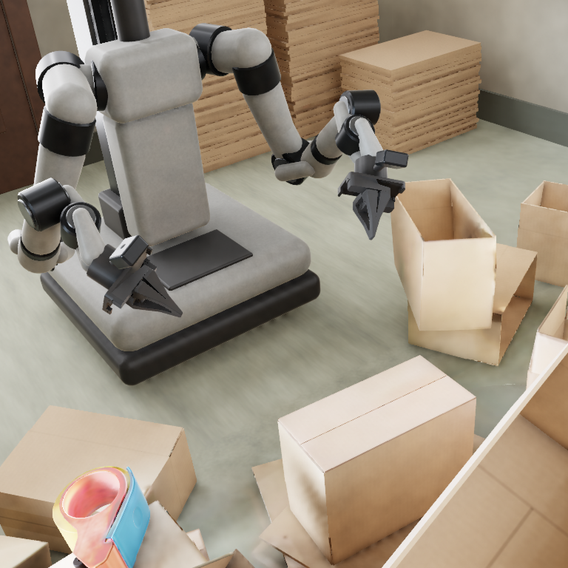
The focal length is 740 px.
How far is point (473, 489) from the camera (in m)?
0.632
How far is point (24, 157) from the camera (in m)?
2.395
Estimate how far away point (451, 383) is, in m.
1.100
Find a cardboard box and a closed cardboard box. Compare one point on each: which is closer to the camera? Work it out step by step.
Cardboard box: at (448, 271), depth ≈ 131.3 cm
Closed cardboard box: at (380, 478), depth ≈ 104.2 cm
Compare the depths: 104.2 < 131.3
Closer: closed cardboard box
